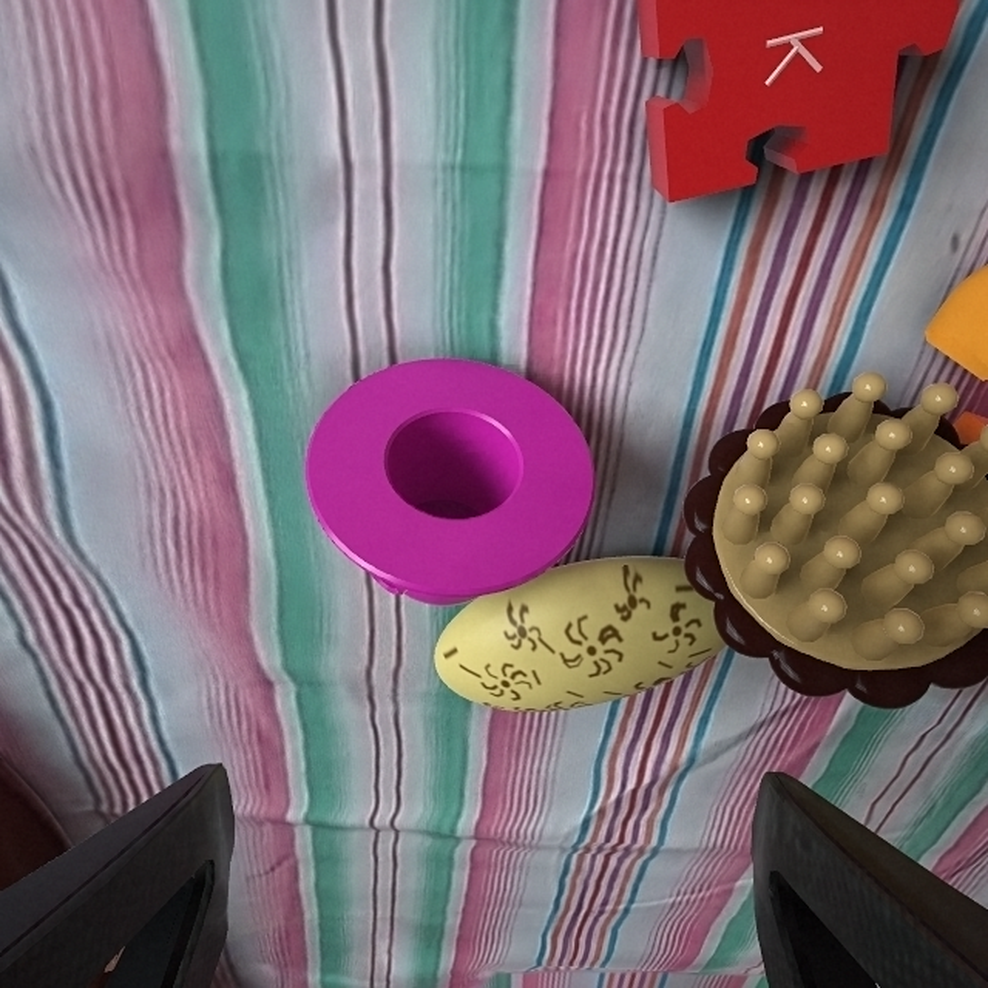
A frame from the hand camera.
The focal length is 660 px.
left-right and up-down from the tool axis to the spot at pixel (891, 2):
right by 59 mm, then up by 109 mm
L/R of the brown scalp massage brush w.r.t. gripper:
right
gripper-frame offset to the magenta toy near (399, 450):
left by 19 mm, then up by 35 mm, then forward by 60 mm
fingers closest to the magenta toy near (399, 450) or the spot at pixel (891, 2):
the magenta toy near (399, 450)
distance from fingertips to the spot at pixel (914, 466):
108 mm
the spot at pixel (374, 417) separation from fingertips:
76 mm
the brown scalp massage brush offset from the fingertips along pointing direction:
38 mm
